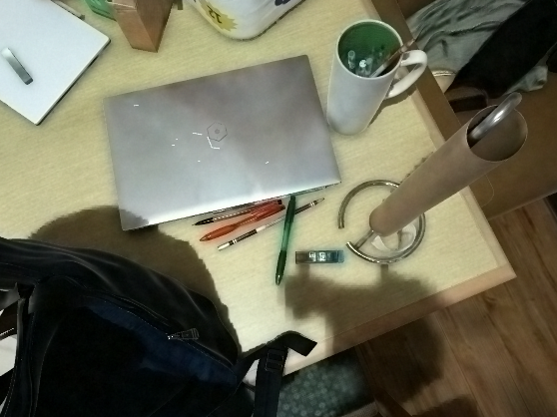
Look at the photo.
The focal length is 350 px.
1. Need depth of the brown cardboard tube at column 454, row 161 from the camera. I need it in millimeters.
285 millimeters
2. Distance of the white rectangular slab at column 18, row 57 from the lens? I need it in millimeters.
639 millimeters
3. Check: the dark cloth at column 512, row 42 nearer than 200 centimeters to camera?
yep
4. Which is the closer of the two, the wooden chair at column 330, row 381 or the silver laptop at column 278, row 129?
the silver laptop
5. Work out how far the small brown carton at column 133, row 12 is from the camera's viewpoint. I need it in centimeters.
57.0 centimeters
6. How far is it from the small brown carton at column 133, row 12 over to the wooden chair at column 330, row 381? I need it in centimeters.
78.7 centimeters
